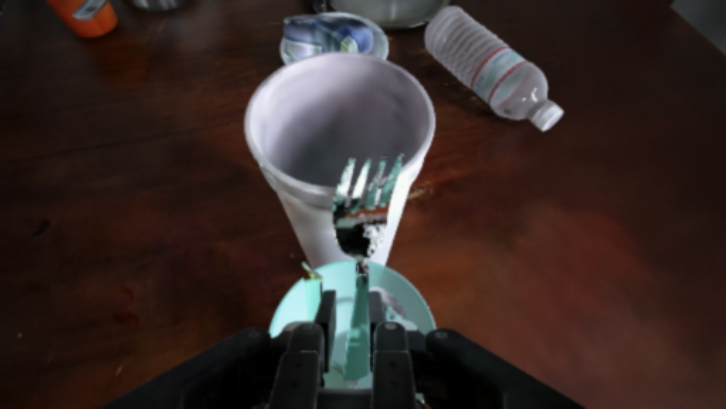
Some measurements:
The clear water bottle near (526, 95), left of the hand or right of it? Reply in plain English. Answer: In the photo, the clear water bottle near (526, 95) is found to the right of the gripper.
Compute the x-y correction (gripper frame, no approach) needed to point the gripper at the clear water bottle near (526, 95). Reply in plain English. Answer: The sideways and vertical offset from the gripper's axis to the clear water bottle near (526, 95) is 184 millimeters right and 136 millimeters up.
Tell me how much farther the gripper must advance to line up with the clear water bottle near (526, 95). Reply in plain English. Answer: Only counting the approach direction, the clear water bottle near (526, 95) is forward of the fingertip plane by 236 millimeters.
